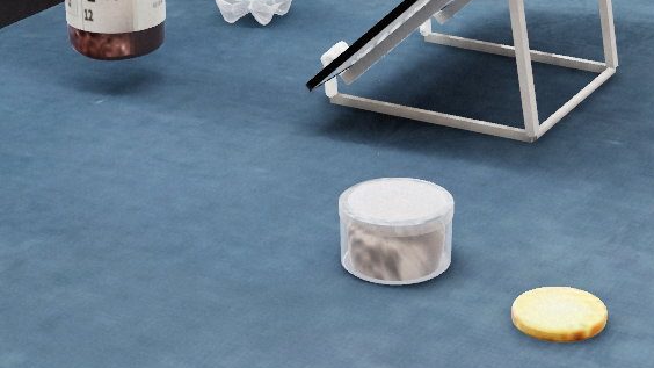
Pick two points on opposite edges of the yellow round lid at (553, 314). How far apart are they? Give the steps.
True span ≈ 4.8 cm
Edge pixels: (511, 314), (606, 314)
Apparent span = 606 - 511 = 95 px
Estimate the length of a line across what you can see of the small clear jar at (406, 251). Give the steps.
True span ≈ 5.9 cm
Edge pixels: (341, 251), (451, 252)
Apparent span = sqrt((451 - 341)^2 + (252 - 251)^2) = 110 px
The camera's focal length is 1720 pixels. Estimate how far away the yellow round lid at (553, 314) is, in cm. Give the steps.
Depth = focal length * true span / apparent span = 1720 * 4.8 / 95 = 86.9 cm
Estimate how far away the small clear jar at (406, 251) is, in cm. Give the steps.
Depth = focal length * true span / apparent span = 1720 * 5.9 / 110 = 92.3 cm
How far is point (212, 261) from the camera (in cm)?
93.0
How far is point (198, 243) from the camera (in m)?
0.951
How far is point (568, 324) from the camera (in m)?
0.855
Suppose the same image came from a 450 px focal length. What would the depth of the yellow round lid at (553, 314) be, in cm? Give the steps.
Depth = focal length * true span / apparent span = 450 * 4.8 / 95 = 22.7 cm
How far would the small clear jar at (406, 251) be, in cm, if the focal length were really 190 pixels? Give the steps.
Depth = focal length * true span / apparent span = 190 * 5.9 / 110 = 10.2 cm
